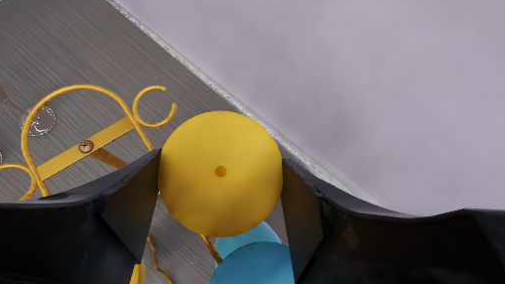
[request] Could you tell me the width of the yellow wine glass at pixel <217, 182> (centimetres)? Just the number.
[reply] 7.4
